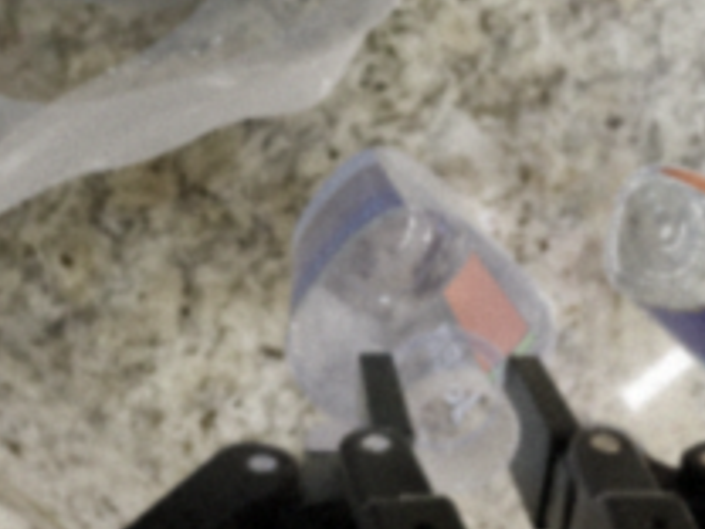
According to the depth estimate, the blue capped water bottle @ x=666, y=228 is 28.2 cm from the camera.
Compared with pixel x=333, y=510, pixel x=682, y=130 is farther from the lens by 21.8 cm.
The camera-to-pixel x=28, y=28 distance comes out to 30.7 cm.
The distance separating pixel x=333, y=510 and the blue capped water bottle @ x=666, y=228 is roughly 21.1 cm.
